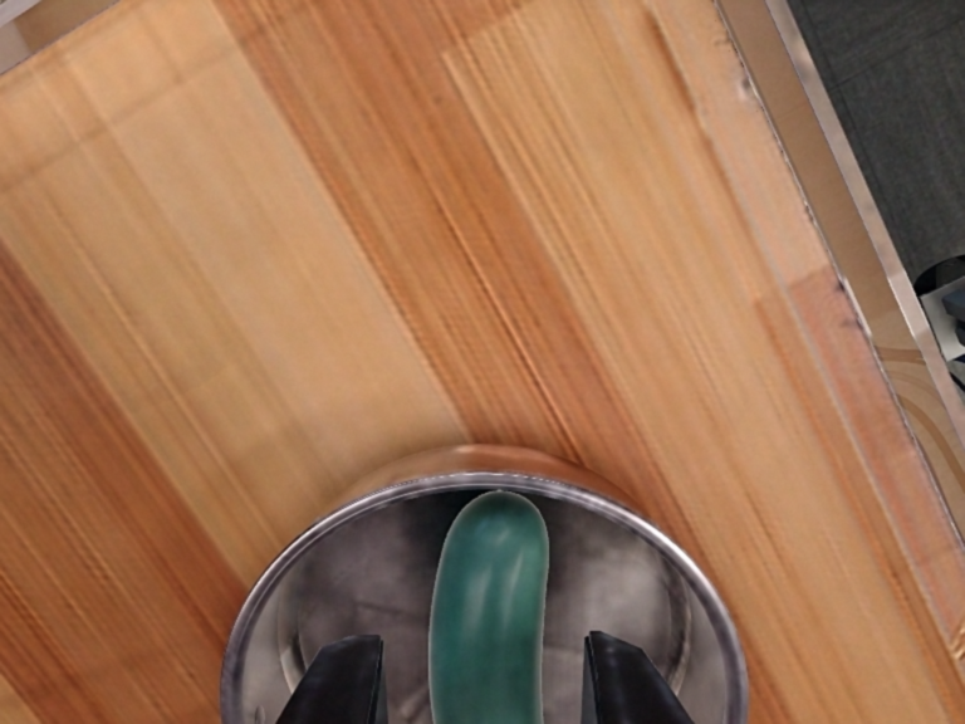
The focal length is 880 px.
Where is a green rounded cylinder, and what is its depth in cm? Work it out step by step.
Position in the image: (496, 684)
Endpoints: (431, 605), (543, 609)
Apparent span = sqrt((543 - 431)^2 + (609 - 605)^2) = 112 px
Real span: about 2.2 cm
Depth = focal length * real span / apparent span = 880 * 2.2 / 112 = 17.3 cm
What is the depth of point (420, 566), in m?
0.188
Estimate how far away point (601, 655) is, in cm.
15.9
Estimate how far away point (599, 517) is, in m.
0.185
